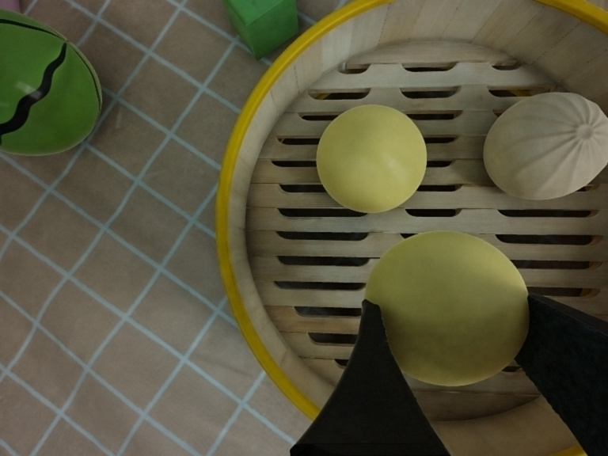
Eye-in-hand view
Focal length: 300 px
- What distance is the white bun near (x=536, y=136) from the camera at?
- ~13.1 cm.
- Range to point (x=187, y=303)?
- ~19.9 cm.
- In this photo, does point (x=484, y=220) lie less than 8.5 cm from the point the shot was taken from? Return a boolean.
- False
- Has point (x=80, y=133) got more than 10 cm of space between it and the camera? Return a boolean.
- True
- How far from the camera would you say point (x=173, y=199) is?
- ~20.1 cm.
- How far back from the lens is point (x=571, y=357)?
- ~8.4 cm.
